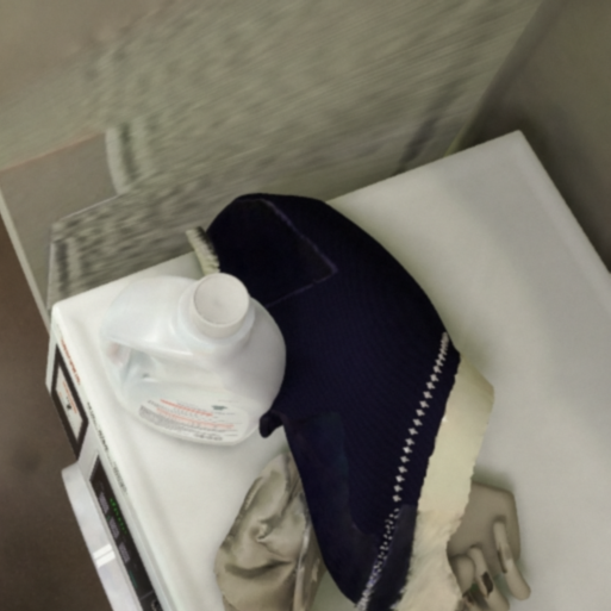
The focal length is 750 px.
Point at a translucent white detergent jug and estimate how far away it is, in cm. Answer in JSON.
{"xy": [162, 380], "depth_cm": 66.6}
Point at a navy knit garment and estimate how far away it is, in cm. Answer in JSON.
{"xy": [392, 454], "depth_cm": 71.5}
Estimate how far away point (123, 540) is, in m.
0.942
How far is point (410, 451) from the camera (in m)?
0.722
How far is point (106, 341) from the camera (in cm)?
68.2
